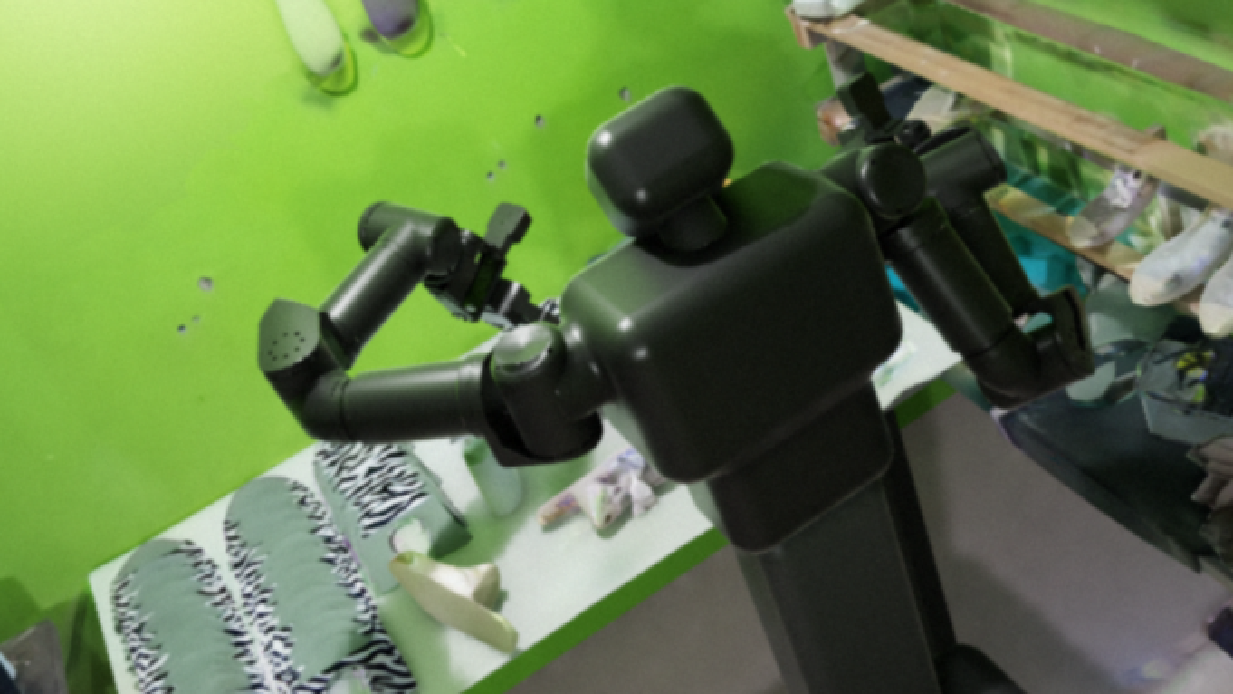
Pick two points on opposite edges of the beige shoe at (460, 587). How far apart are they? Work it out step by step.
Real size ≈ 8.5 cm
Edge pixels: (443, 623), (471, 567)
Size in the image = √((471 - 443)² + (623 - 567)²) = 63 px
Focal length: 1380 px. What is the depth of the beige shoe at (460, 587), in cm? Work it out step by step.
Distance from the camera = focal length × real size / size in the image = 1380 × 8.5 / 63 = 186.2 cm
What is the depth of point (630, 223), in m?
1.488
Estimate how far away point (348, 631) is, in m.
1.830
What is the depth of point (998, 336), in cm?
159.4
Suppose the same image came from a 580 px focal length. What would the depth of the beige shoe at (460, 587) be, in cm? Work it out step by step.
Distance from the camera = focal length × real size / size in the image = 580 × 8.5 / 63 = 78.3 cm
